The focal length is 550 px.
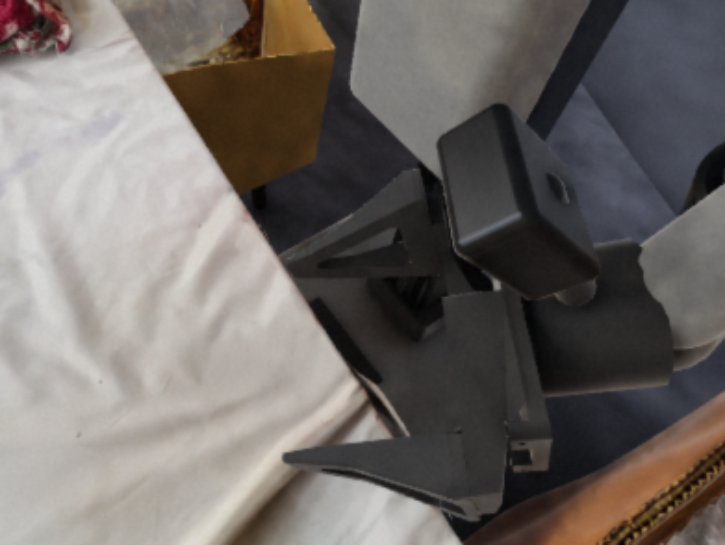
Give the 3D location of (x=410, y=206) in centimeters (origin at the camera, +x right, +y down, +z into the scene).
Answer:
(1.9, -2.9, 23.8)

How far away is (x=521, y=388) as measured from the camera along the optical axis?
189 mm

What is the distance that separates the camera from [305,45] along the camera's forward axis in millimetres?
951

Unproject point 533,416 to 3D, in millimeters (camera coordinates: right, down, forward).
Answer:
(53, 46, 186)

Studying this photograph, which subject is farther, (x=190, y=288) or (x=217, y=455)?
(x=190, y=288)

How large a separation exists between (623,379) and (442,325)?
33.20 inches

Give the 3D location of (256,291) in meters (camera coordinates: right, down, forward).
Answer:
(-0.081, 0.014, 0.400)

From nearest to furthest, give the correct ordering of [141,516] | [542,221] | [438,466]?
1. [542,221]
2. [438,466]
3. [141,516]

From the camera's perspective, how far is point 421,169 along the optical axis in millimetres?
738

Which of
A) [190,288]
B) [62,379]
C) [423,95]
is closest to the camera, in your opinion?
[62,379]

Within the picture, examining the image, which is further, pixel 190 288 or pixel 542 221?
pixel 190 288

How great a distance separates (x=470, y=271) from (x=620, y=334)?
0.085m

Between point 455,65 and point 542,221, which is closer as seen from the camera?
point 542,221

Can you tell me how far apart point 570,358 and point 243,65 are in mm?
721

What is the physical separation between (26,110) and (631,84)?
6.023ft

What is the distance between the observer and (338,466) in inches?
8.20

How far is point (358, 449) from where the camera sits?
8.04 inches

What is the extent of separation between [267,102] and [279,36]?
0.290 m

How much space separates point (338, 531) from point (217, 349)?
5.45 inches

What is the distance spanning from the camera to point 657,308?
0.655ft

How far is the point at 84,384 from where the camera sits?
0.348m

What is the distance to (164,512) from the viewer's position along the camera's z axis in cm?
31.9

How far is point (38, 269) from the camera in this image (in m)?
0.382
